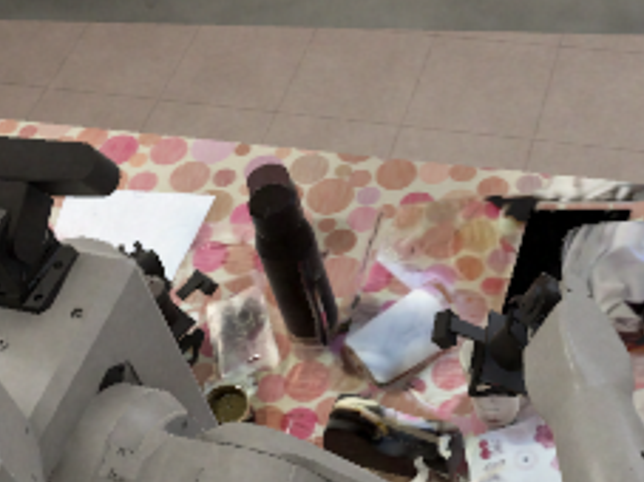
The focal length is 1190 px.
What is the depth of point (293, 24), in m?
3.714
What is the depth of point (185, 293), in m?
1.901
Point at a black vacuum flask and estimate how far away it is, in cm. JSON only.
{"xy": [290, 265], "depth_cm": 178.9}
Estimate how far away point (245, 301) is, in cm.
201.2
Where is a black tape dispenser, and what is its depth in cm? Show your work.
Position in the image: (350, 423)
Opposite edges: (329, 422), (459, 460)
Apparent size = √((459 − 329)² + (460 − 422)²) = 135 px
Physical size ≈ 19.9 cm
Depth = focal length × physical size / apparent size = 1190 × 19.9 / 135 = 175.4 cm
